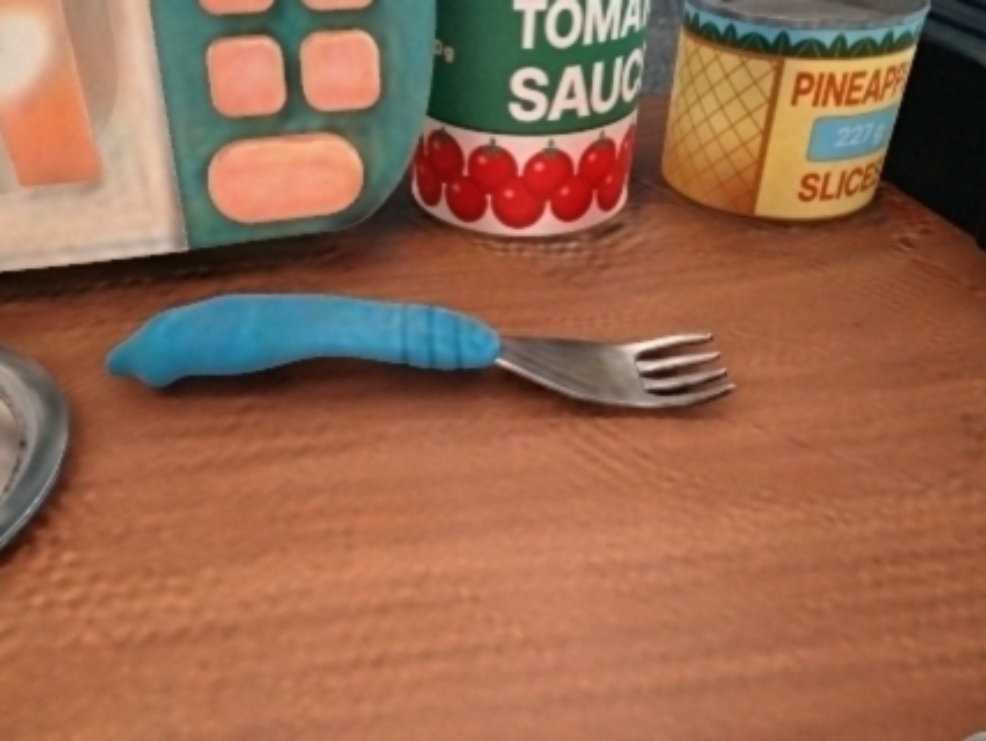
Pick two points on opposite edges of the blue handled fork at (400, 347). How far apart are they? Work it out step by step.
Actual size: about 12.3 cm
Edge pixels: (134, 335), (709, 363)
Size in pixels = sqrt((709 - 134)^2 + (363 - 335)^2) = 576 px
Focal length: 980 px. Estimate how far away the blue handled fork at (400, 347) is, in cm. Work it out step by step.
Distance = focal length * actual size / size in pixels = 980 * 12.3 / 576 = 20.9 cm
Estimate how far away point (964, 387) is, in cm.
21.5
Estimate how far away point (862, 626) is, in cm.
15.9
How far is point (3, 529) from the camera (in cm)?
16.9
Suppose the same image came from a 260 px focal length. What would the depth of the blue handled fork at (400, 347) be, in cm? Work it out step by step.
Distance = focal length * actual size / size in pixels = 260 * 12.3 / 576 = 5.6 cm
